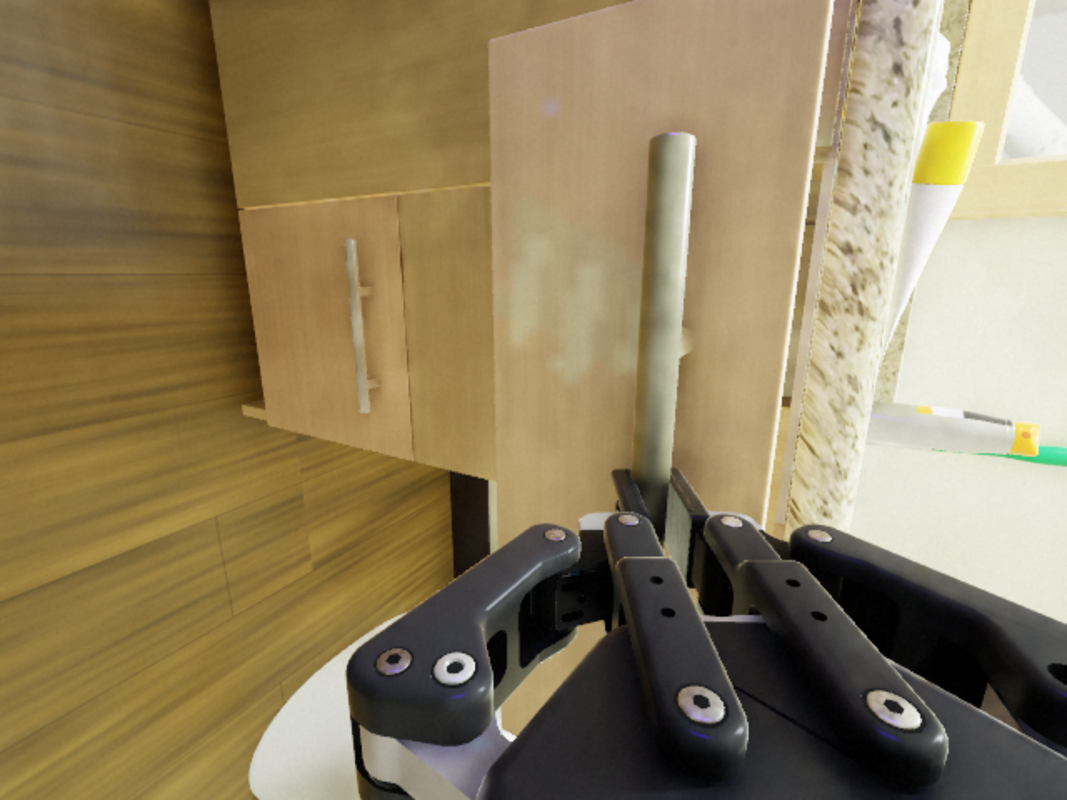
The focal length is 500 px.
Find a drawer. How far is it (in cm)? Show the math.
Location: (299, 269)
Opposite edges: (318, 203), (333, 441)
Span in the image = sqrt((333 - 318)^2 + (441 - 203)^2) = 238 px
True span ≈ 30.6 cm
Depth = focal length * true span / span in the image = 500 * 30.6 / 238 = 64.3 cm
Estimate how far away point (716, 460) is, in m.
0.169
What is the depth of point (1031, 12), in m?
0.633
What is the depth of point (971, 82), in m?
0.665
